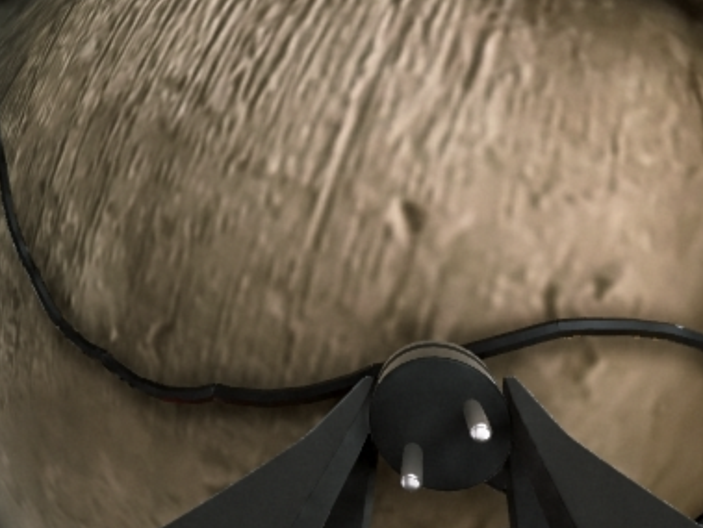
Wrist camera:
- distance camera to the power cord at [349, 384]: 12 cm
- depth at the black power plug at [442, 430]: 8 cm
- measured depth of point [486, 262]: 12 cm
